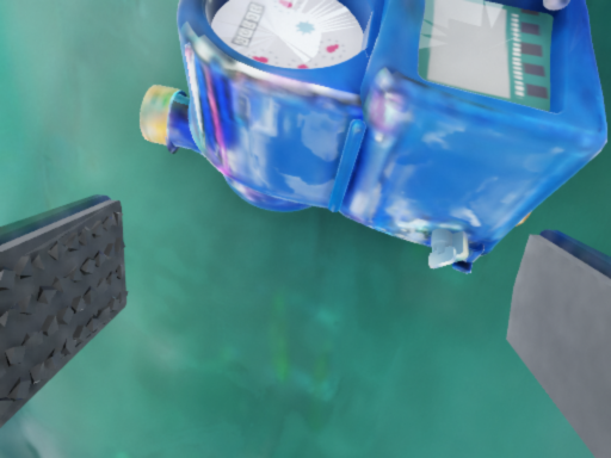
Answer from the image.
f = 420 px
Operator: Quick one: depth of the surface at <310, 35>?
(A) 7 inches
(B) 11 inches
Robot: A
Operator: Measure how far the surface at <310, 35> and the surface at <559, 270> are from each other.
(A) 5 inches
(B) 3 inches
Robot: A
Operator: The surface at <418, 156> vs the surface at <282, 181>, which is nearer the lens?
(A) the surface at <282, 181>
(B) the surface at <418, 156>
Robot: B
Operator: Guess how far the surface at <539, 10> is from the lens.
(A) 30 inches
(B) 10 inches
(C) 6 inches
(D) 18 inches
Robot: C
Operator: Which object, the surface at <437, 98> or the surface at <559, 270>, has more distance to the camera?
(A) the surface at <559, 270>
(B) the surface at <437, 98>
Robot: B
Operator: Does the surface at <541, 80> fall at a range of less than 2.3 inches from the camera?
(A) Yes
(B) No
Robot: B
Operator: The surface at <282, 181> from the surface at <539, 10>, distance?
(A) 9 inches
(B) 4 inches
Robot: B
